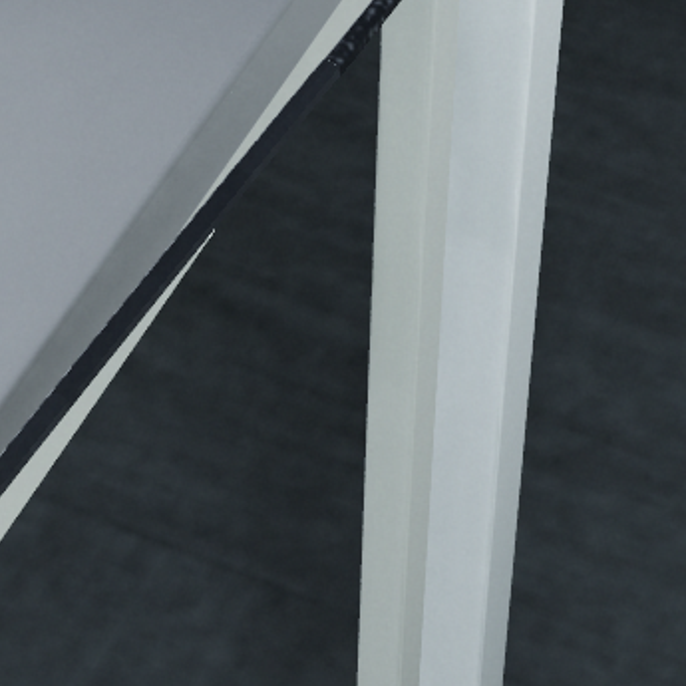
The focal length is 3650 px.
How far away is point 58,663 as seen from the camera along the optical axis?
1.540 metres

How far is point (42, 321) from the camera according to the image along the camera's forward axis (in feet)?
2.458

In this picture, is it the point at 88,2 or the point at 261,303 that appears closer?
the point at 88,2

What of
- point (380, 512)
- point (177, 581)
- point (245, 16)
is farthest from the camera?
point (177, 581)

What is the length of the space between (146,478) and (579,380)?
20.2 centimetres

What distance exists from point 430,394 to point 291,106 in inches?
13.16

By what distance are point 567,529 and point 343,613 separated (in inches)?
4.26

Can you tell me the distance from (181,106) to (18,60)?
39 mm

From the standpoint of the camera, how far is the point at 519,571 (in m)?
1.576

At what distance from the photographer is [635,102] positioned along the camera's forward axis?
5.772 feet

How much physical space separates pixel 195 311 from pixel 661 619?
0.265 m

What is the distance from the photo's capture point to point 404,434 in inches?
43.37

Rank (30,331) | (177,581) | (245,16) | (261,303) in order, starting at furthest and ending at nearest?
(261,303), (177,581), (245,16), (30,331)

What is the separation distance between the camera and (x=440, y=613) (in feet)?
4.471

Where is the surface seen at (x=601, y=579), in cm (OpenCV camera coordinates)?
(11.1, 10.2, 157.4)

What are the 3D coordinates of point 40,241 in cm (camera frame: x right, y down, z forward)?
(-6.3, -2.1, 76.3)

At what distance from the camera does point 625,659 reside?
5.077ft

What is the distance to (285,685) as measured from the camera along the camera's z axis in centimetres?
153.5

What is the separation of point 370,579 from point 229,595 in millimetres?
406

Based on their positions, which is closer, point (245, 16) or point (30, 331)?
point (30, 331)

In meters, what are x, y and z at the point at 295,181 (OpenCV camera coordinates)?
(-0.023, -0.076, 1.722)

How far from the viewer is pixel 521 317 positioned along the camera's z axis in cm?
124.0

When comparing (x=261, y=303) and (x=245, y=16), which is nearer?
(x=245, y=16)
